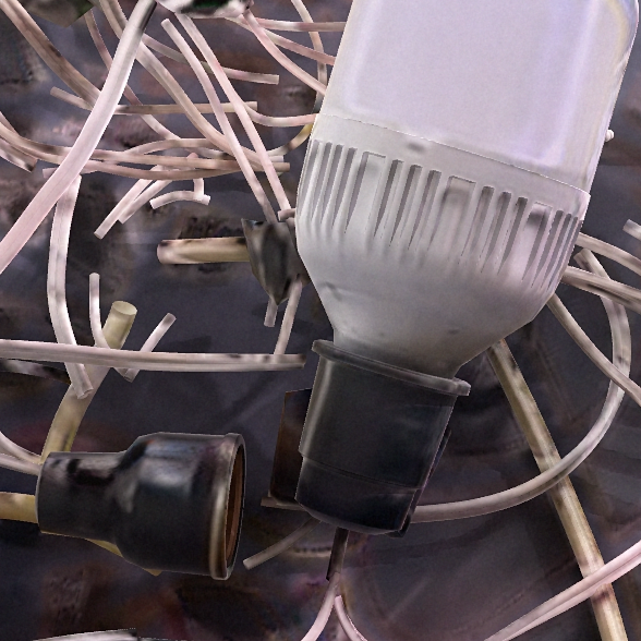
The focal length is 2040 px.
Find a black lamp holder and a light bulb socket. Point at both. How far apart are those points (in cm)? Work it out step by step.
Black lamp holder: at (125, 496), depth ≈ 56.7 cm
Light bulb socket: at (382, 454), depth ≈ 57.3 cm
Gap across the image ≈ 7.2 cm
Depth gap = 57.3 - 56.7 = 0.6 cm
Total distance = sqrt(gap across the image^2 + depth gap^2) = sqrt(7.2^2 + 0.6^2) = 7.2 cm
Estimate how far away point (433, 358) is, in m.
0.576
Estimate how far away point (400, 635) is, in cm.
61.0
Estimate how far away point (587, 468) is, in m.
0.644
